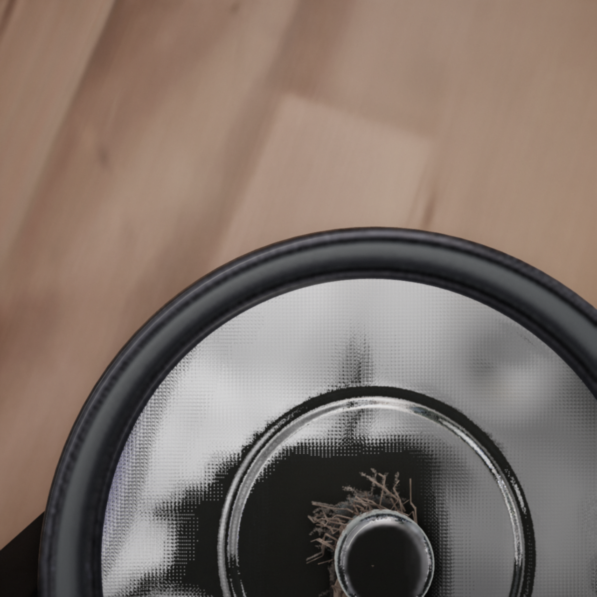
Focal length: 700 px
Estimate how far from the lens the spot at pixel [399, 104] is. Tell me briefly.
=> Maybe 18.3cm.
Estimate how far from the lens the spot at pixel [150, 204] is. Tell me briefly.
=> Maybe 17.8cm.
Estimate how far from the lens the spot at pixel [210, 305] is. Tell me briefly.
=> Maybe 8.6cm.
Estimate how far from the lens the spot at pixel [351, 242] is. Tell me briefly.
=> Maybe 8.3cm.
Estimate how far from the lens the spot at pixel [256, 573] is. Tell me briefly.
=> Maybe 8.4cm.
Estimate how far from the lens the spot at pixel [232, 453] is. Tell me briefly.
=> Maybe 8.6cm.
